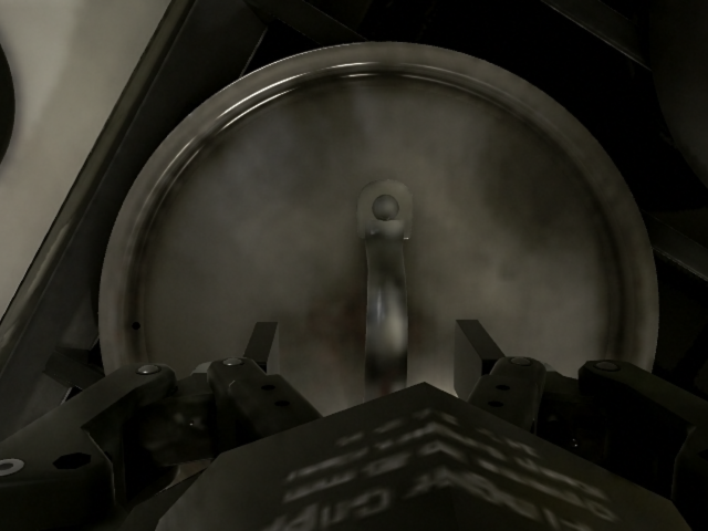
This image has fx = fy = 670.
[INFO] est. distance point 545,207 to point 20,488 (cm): 18.4
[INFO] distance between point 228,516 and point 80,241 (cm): 20.0
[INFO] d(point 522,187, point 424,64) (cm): 5.3
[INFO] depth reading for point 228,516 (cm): 6.2
